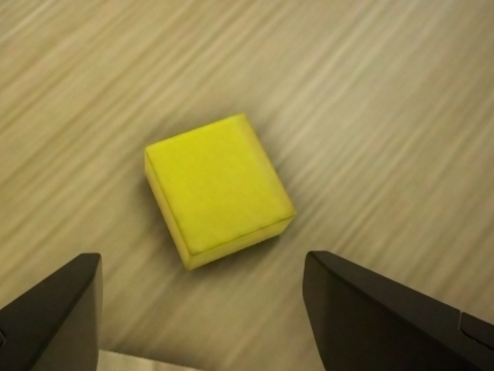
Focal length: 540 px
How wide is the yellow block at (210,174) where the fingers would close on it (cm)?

3.2 cm

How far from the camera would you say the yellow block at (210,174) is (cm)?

13.9 cm

